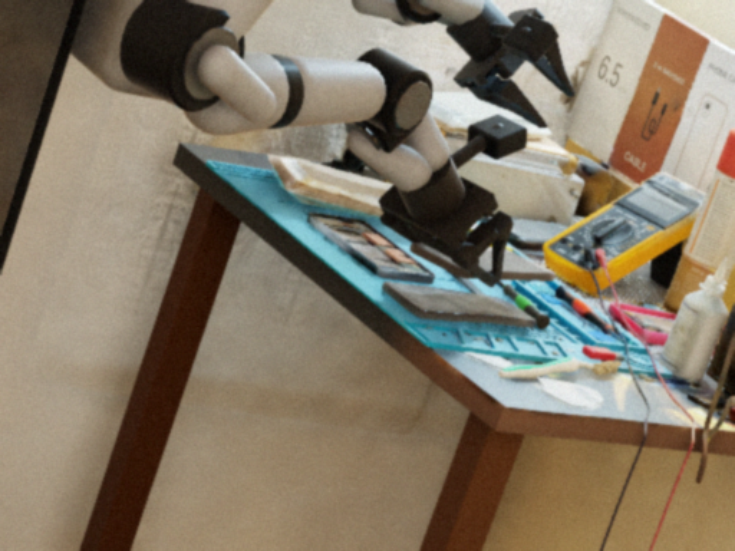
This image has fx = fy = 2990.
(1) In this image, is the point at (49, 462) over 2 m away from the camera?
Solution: Yes.
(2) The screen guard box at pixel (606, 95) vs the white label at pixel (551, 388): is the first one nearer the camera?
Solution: No.
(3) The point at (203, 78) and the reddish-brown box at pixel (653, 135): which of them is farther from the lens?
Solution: reddish-brown box at pixel (653, 135)
